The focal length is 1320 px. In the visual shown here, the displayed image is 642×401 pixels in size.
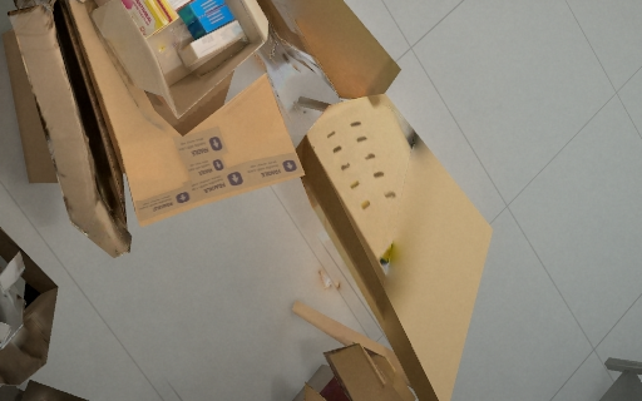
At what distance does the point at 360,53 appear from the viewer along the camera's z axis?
3662 millimetres

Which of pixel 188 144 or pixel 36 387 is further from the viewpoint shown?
pixel 36 387

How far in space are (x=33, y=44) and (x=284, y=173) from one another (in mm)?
625

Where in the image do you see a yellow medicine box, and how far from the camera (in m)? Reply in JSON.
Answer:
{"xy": [168, 8], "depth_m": 2.869}

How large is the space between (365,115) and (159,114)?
1.815 ft

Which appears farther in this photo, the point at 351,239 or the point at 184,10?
the point at 351,239

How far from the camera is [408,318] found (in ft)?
10.985

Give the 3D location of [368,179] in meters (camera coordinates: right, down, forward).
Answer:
(0.116, -0.051, 3.280)

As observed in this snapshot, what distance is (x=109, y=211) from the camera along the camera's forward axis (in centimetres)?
284.1

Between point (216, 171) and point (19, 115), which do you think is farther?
point (19, 115)

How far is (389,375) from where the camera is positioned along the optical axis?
3.448 metres

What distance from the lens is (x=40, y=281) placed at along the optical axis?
10.407ft

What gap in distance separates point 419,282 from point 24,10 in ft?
3.961

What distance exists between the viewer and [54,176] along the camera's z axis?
3.133m

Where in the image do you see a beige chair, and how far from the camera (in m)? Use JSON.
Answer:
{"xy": [428, 285], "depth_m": 3.382}

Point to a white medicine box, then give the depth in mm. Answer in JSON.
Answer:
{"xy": [196, 53], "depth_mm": 2895}

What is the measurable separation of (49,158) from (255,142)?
0.519 m

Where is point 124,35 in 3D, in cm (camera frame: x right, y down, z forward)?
(-41.5, -34.9, 280.2)

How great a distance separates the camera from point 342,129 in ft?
10.629

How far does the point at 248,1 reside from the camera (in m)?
2.976
